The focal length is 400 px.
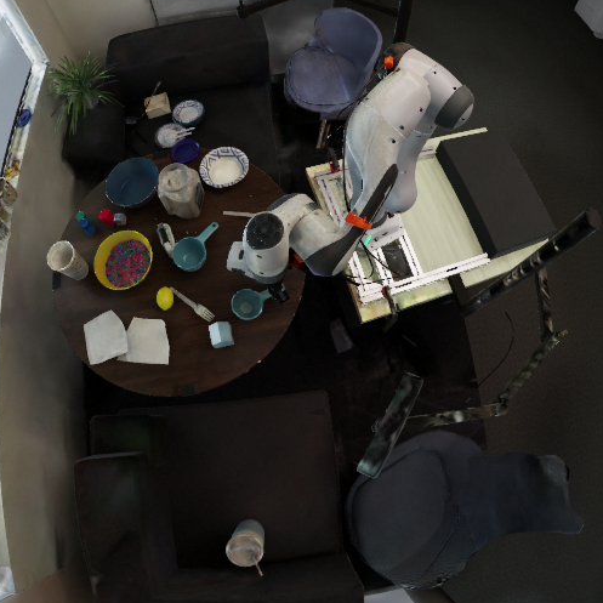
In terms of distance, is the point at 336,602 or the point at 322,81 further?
the point at 322,81

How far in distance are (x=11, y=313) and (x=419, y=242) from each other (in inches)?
61.96

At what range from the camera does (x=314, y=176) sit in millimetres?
1438

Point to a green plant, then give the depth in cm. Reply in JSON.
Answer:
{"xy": [78, 81], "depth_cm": 160.5}

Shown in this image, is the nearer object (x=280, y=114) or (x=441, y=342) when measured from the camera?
(x=441, y=342)

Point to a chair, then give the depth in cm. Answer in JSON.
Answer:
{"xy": [341, 51], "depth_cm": 211.3}

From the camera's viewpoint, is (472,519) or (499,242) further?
(472,519)

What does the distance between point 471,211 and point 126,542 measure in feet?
5.56

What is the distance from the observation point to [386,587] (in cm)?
176.5

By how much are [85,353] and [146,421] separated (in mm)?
523

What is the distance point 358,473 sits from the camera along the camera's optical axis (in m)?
1.95

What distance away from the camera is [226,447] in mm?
1632

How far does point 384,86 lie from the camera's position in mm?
643

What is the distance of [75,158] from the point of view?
179.1 centimetres

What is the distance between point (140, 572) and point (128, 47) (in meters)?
2.51

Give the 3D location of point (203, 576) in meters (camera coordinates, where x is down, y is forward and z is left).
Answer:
(1.146, 1.366, 0.349)

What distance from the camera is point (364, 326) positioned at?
2161mm

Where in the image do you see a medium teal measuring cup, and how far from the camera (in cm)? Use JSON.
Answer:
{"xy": [252, 301], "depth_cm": 105.5}

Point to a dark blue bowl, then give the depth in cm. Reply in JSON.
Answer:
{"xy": [142, 178], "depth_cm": 114.8}

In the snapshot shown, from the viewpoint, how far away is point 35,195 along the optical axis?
1.53 m

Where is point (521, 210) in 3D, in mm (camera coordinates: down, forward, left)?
(-311, 1334, -829)

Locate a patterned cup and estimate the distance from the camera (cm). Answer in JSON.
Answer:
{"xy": [67, 259], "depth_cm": 102.9}
